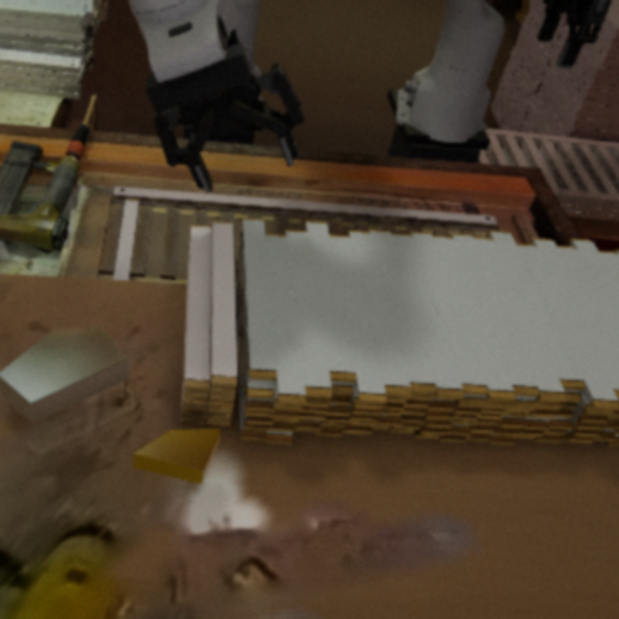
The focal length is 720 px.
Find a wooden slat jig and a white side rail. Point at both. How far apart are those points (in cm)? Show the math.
Wooden slat jig: at (98, 217), depth ≈ 117.6 cm
White side rail: at (363, 215), depth ≈ 125.8 cm
Offset across the image ≈ 44.9 cm
Depth offset = 125.8 - 117.6 = 8.2 cm
Distance = sqrt(offset across the image^2 + depth offset^2) = sqrt(44.9^2 + 8.2^2) = 45.6 cm
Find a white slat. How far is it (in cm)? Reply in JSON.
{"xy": [191, 379], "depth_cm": 64.5}
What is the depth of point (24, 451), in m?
0.641
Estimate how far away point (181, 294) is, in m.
0.811
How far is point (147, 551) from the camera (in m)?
0.581
